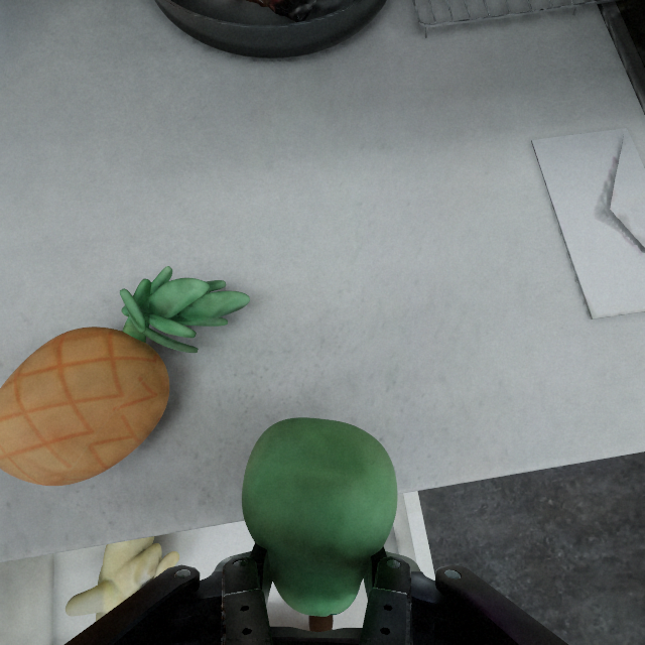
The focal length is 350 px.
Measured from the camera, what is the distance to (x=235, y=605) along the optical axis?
9.6 centimetres

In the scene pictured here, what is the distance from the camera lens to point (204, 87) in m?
0.315

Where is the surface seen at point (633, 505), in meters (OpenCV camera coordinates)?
(0.946, 0.557, 1.050)

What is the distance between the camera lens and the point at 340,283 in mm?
274

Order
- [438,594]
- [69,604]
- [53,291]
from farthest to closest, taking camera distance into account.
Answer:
[69,604] → [53,291] → [438,594]

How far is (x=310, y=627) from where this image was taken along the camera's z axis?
160mm

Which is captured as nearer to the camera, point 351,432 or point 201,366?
point 351,432

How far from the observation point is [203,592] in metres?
0.116

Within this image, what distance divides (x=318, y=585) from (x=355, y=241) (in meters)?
0.226

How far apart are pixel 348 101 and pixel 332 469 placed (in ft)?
1.040

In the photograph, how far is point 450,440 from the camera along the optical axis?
0.249m

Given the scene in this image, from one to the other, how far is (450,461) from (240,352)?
17.2 centimetres

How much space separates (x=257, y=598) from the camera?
0.323 feet

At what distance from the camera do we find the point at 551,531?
3.382 feet

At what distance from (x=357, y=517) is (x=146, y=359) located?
0.156 meters

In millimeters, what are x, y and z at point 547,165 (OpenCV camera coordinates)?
(195, -136, 299)

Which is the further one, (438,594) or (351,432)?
(351,432)
